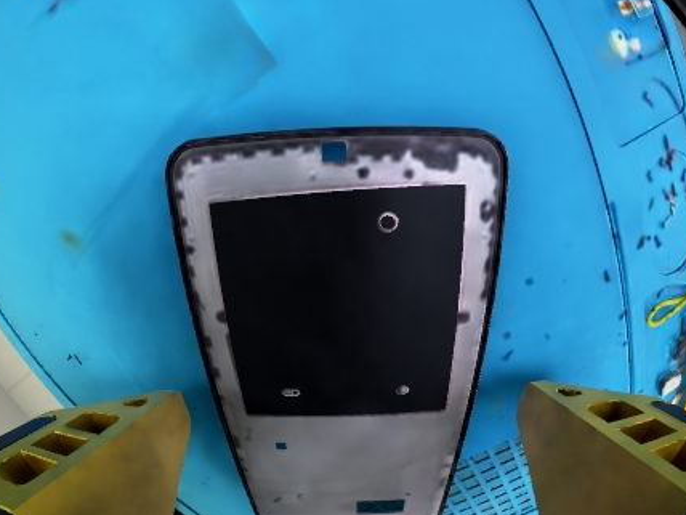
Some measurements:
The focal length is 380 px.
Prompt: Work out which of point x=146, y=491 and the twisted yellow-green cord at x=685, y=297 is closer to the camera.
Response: Out of point x=146, y=491 and the twisted yellow-green cord at x=685, y=297, closest to the camera is point x=146, y=491.

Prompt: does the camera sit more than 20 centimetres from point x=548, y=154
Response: no

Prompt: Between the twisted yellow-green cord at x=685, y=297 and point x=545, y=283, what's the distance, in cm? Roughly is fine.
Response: A straight line from the twisted yellow-green cord at x=685, y=297 to point x=545, y=283 would be 6 centimetres long.

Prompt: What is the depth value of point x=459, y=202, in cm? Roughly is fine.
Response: The range from the camera to point x=459, y=202 is 8 centimetres.

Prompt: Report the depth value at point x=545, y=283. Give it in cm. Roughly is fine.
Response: Measured from the camera, point x=545, y=283 is 9 centimetres away.

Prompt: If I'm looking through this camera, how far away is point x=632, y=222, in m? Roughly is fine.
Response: The range from the camera to point x=632, y=222 is 0.08 metres.

